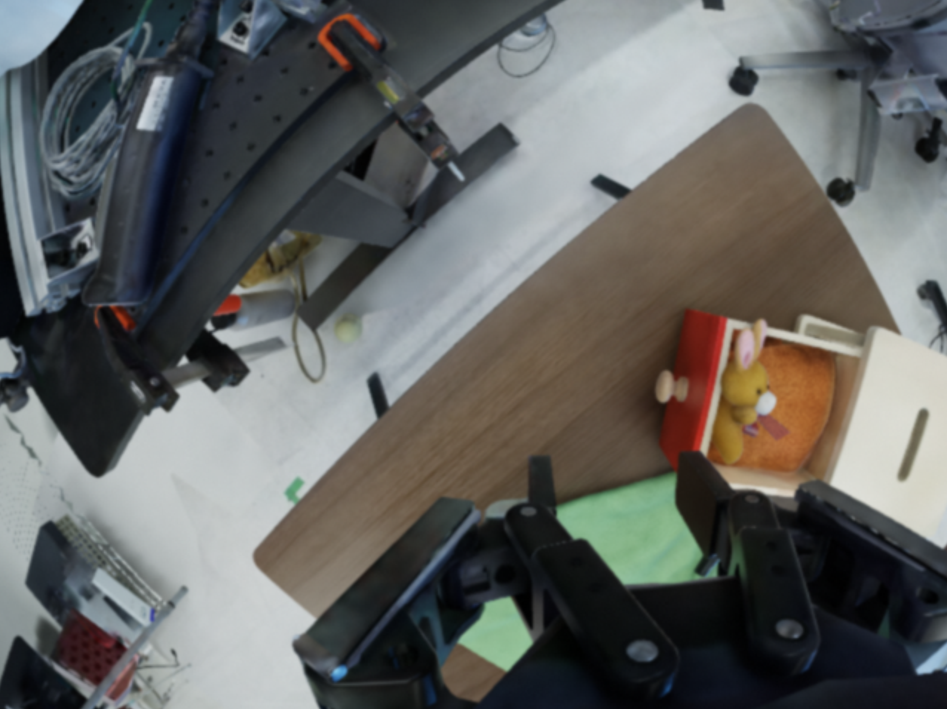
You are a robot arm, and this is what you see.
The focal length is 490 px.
Prompt: How far in the gripper's pointing direction does the spot at (358, 518) lie beyond the fingertips?
[A] 12 centimeters
[B] 7 centimeters
[C] 21 centimeters
Response: [C] 21 centimeters

Prompt: Would lining up on the orange bunny doll located at (753, 399) mean heading right?
[A] No
[B] Yes
Response: [B] Yes

Prompt: How far ahead along the tool axis is the orange bunny doll located at (753, 399) from the TCP?
[A] 12 centimeters
[B] 39 centimeters
[C] 72 centimeters
[D] 22 centimeters
Response: [A] 12 centimeters

Prompt: how much further does the gripper need to advance to be level with the spot at (717, 291)
[A] 22 centimeters
[B] 46 centimeters
Response: [A] 22 centimeters

